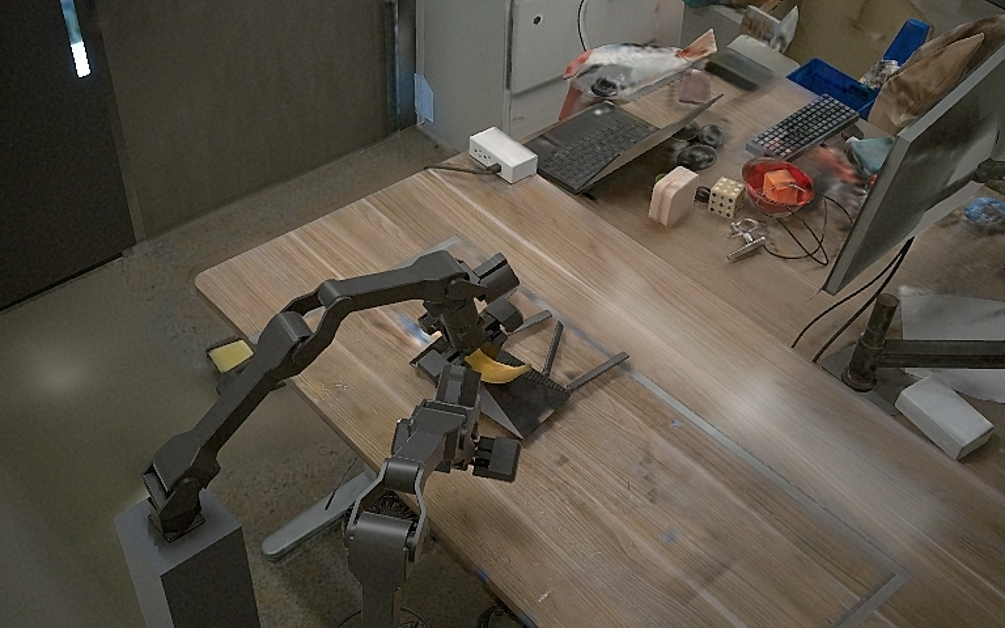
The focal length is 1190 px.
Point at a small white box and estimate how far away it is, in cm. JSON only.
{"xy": [961, 438], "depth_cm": 199.3}
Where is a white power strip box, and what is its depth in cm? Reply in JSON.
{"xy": [520, 165], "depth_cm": 245.5}
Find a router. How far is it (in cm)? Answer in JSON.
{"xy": [520, 415], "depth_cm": 196.4}
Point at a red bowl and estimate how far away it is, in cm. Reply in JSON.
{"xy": [772, 182], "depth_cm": 246.9}
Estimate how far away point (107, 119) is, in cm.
326.7
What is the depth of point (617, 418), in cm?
200.4
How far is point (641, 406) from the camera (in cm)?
202.6
